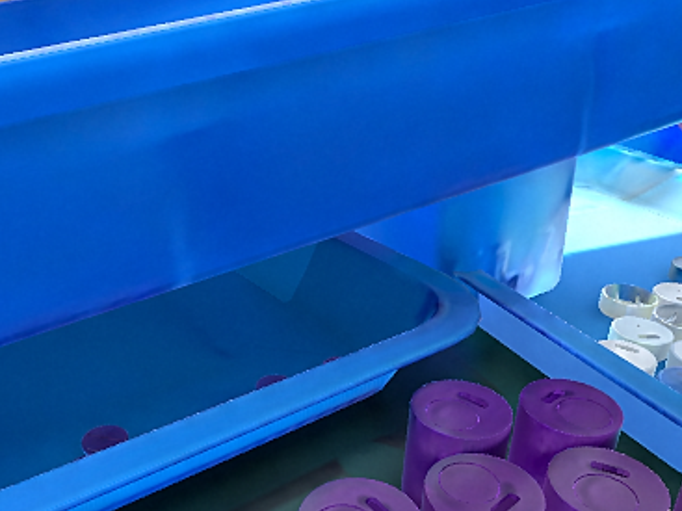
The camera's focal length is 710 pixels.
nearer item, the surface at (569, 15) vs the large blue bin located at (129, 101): The large blue bin located at (129, 101).
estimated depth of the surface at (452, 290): 9.9 inches.
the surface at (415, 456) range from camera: 7.4 inches.
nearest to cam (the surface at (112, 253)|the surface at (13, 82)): The surface at (13, 82).
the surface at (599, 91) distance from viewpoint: 8.5 inches.
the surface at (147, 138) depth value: 6.1 inches.
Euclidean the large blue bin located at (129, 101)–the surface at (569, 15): 4.8 inches.
